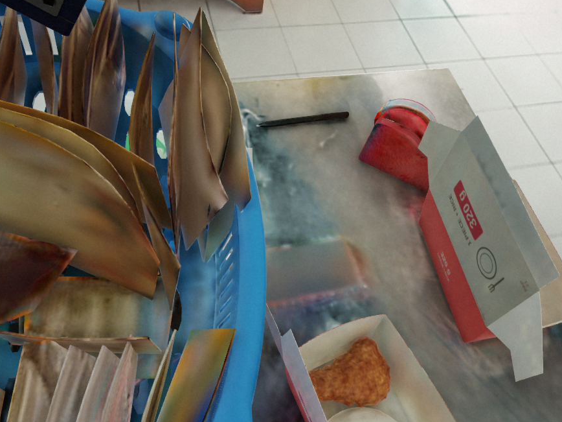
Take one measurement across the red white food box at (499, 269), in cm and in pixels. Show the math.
Real size ≈ 26.4 cm
Opposite edges: (436, 122), (543, 371)
Apparent size = √((543 − 436)² + (371 − 122)²) = 271 px
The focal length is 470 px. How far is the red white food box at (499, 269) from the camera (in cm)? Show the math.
Depth = focal length × real size / apparent size = 470 × 26.4 / 271 = 45.8 cm
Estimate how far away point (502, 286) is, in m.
0.437
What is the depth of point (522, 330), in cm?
41.9
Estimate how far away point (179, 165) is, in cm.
20.8
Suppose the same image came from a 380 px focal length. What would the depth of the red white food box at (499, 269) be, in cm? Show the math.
Depth = focal length × real size / apparent size = 380 × 26.4 / 271 = 37.0 cm
